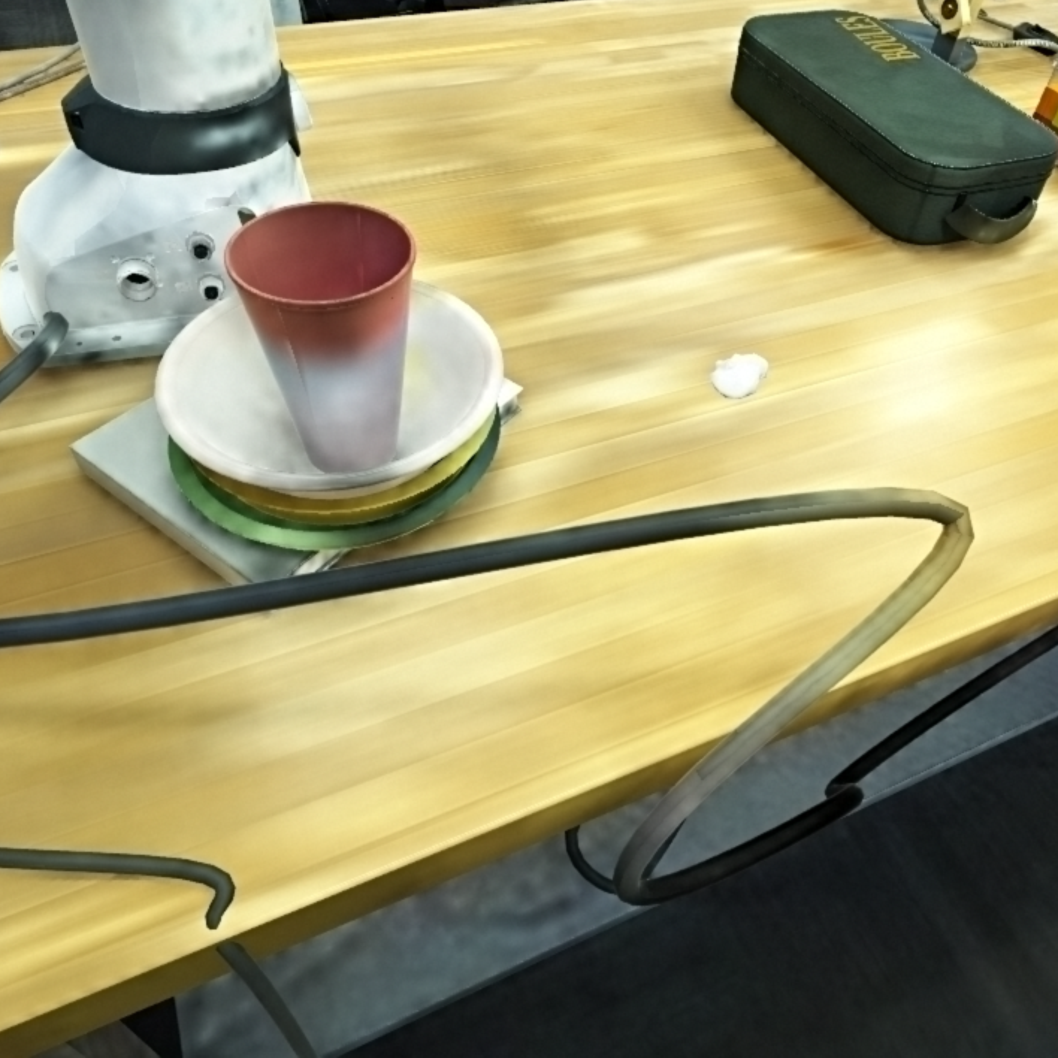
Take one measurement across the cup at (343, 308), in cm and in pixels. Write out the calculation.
Actual size ≈ 12.7 cm
Opposite edges: (297, 203), (398, 435)
Size in the image = √((398 - 297)² + (435 - 203)²) = 253 px
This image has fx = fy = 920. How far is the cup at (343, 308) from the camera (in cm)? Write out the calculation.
Distance from the camera = focal length × actual size / size in the image = 920 × 12.7 / 253 = 46.2 cm
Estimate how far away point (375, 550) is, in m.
0.504
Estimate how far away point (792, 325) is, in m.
0.678
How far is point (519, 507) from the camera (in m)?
0.534
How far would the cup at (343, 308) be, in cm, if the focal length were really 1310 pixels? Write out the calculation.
Distance from the camera = focal length × actual size / size in the image = 1310 × 12.7 / 253 = 65.8 cm
